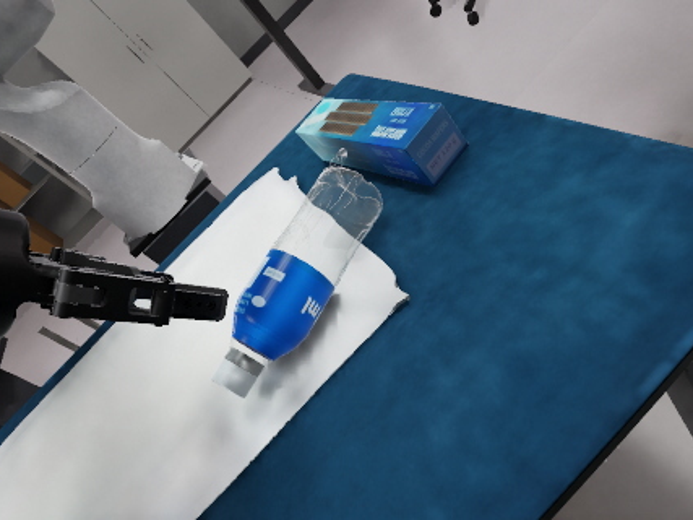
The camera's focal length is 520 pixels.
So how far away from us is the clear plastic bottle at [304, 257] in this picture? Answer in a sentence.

The camera is separated from the clear plastic bottle at [304, 257] by 41.2 centimetres.

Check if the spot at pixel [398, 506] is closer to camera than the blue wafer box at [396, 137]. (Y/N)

Y

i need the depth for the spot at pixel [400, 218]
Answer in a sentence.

The camera depth at the spot at pixel [400, 218] is 45.8 centimetres.

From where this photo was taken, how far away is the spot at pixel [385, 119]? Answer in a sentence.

The range from the camera to the spot at pixel [385, 119] is 47.6 centimetres.

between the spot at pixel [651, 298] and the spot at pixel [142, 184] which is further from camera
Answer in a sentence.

Checking the spot at pixel [651, 298] against the spot at pixel [142, 184], the farther from the camera turns out to be the spot at pixel [142, 184].

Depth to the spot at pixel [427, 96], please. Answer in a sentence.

Along the camera's viewing axis, the spot at pixel [427, 96] is 56.1 centimetres out.

